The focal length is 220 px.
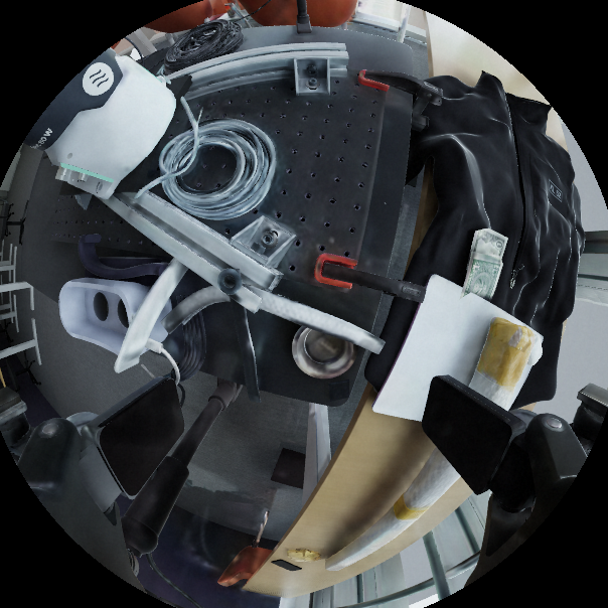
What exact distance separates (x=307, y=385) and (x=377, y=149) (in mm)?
281

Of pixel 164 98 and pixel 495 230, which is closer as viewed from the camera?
pixel 164 98

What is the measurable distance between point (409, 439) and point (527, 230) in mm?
396

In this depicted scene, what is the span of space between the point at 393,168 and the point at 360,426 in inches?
14.03

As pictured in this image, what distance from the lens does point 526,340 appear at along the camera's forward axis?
0.591 feet

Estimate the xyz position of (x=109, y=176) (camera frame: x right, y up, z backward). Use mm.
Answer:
(-214, 143, -150)

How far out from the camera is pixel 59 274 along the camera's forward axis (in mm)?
259

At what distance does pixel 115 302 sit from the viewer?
221mm

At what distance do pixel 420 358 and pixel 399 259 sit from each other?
77.5 cm

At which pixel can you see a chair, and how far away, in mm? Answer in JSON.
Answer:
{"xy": [256, 554], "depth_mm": 837}

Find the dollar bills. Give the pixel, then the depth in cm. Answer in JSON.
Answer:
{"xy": [484, 258], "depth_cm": 22.1}

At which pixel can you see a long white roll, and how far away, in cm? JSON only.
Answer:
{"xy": [370, 540], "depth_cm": 27.6}

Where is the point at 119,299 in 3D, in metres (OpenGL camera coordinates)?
(-0.240, 0.007, -0.220)

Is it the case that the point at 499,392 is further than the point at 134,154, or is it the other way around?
the point at 499,392

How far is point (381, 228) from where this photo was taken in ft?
0.721

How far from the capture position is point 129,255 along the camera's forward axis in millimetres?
242

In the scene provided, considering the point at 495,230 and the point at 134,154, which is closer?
the point at 134,154

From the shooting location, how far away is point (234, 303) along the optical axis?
195 millimetres

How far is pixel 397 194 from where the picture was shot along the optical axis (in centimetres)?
21.2

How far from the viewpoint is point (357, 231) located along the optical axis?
21.1 cm
